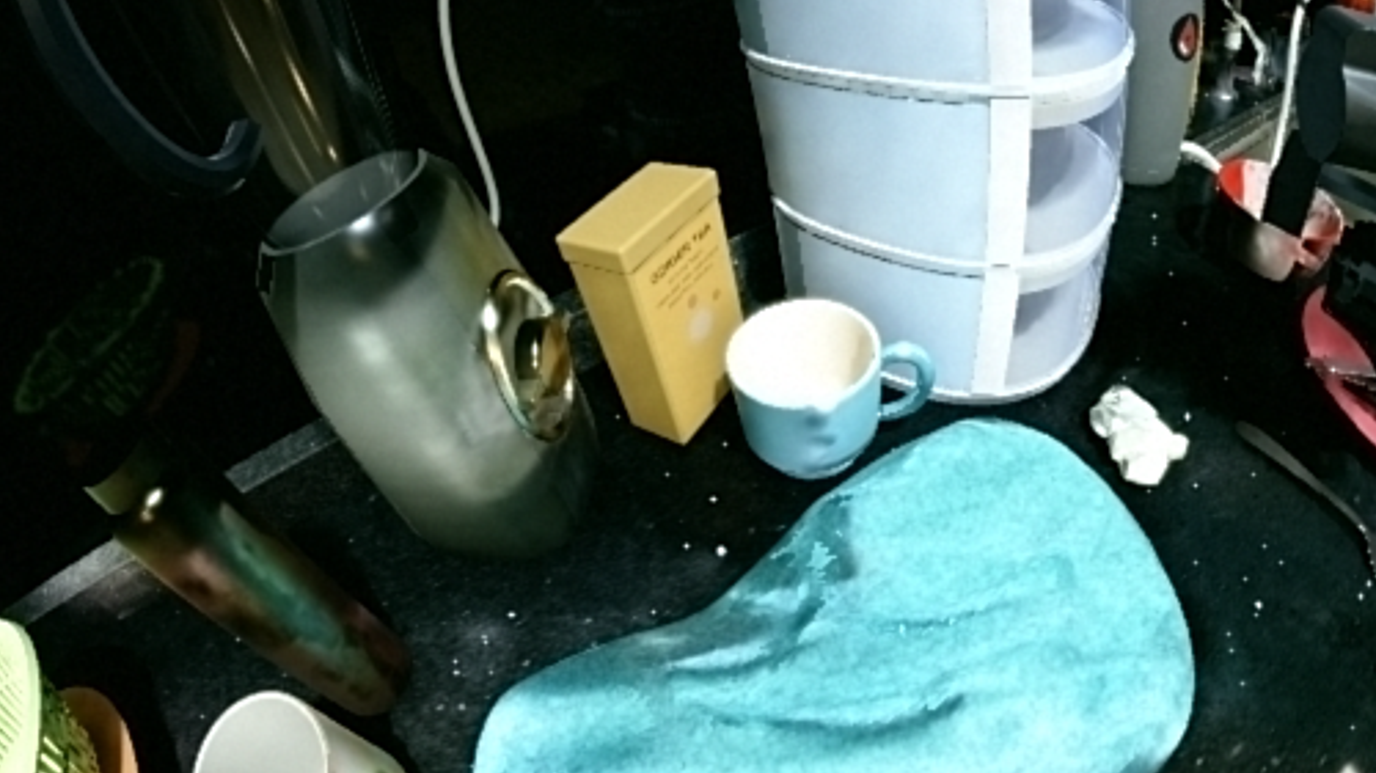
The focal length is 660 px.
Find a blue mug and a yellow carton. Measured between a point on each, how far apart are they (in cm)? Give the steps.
Blue mug: at (804, 422), depth ~ 34.2 cm
Yellow carton: at (626, 281), depth ~ 34.8 cm
Gap in the image plane ~ 12.0 cm
Depth gap = 34.8 - 34.2 = 0.6 cm
Distance = sqrt(gap in the image plane**2 + depth gap**2) = sqrt(12.0**2 + 0.6**2) = 12.0 cm
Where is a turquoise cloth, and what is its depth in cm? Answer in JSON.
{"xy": [865, 719], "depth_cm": 27.2}
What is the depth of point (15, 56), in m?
0.223
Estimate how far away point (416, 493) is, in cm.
35.4
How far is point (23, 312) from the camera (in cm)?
30.8
